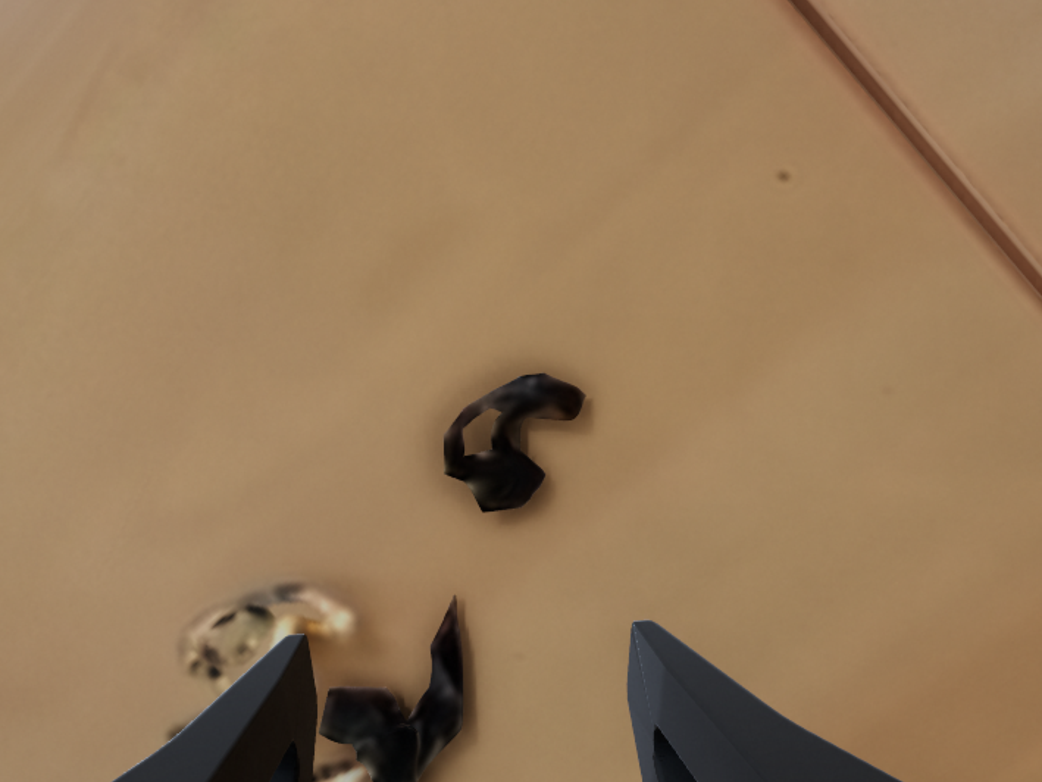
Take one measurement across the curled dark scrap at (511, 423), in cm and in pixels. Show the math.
Actual size ≈ 3.4 cm
Opposite edges: (473, 495), (539, 373)
Size in the image = √((539 - 473)² + (495 - 373)²) = 139 px
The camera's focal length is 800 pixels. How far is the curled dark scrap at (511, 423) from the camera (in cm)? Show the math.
Depth = focal length × actual size / size in the image = 800 × 3.4 / 139 = 19.6 cm
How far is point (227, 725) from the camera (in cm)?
8.3
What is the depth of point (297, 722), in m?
0.104
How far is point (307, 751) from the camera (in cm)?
10.9
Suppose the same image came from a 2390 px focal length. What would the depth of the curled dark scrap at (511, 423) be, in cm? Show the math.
Depth = focal length × actual size / size in the image = 2390 × 3.4 / 139 = 58.5 cm
